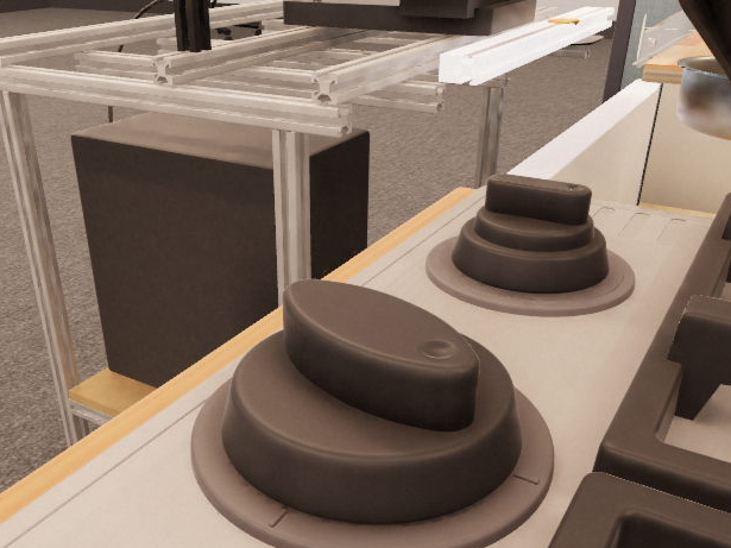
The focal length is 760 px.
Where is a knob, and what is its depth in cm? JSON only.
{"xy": [376, 402], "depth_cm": 10.7}
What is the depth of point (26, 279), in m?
1.504
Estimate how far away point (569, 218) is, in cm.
16.8
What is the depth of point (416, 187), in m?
1.997
